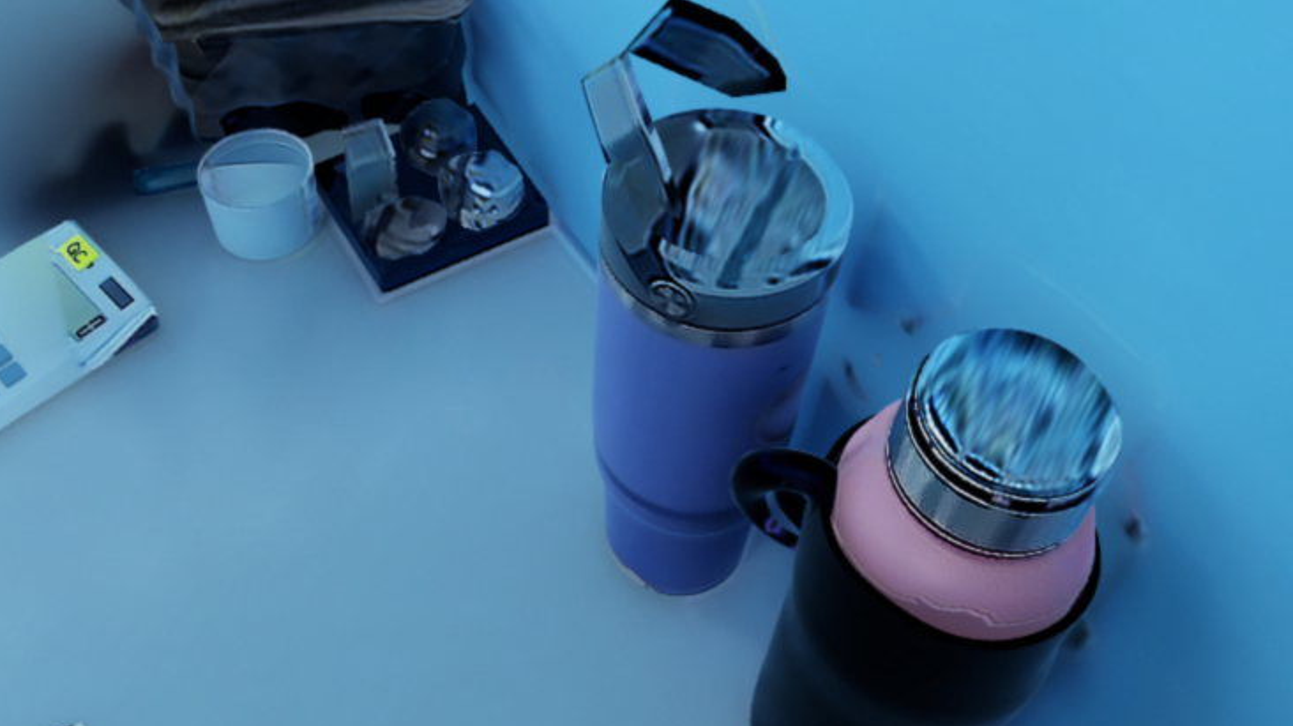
Q: Could a parallel gripper set to 3 cm close around the translucent cup? Write 1 for yes and 0 for no.
A: 0
Q: Between the translucent cup and the purple tumbler near 700,389, which is nearer the lens?
A: purple tumbler
